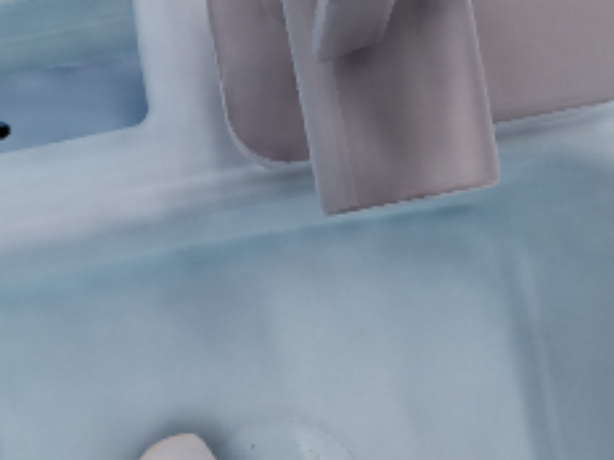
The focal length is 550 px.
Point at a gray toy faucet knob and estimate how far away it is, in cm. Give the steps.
Location: (390, 46)
Opposite edges: (291, 54), (473, 21)
Size in pixels = √((473 - 291)² + (54 - 21)²) = 185 px
Actual size ≈ 2.4 cm
Distance from the camera = focal length × actual size / size in pixels = 550 × 2.4 / 185 = 7.1 cm
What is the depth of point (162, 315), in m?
0.18
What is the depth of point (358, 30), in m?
0.06
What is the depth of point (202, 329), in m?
0.18
